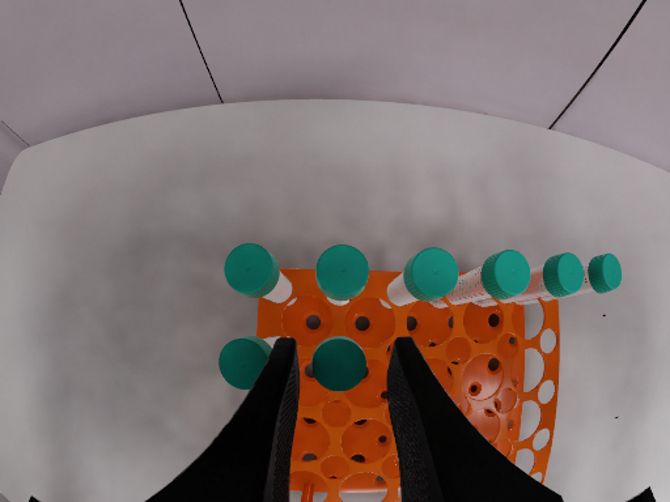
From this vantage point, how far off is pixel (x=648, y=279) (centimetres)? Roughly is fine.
23 centimetres
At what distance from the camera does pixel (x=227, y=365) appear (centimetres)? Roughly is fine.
10 centimetres
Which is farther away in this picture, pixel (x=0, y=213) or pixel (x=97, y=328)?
Pixel (x=0, y=213)
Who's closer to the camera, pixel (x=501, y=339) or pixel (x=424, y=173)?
Pixel (x=501, y=339)
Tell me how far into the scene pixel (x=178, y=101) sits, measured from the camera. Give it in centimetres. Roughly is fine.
29 centimetres
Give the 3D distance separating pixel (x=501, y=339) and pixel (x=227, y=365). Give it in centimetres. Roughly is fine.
21 centimetres
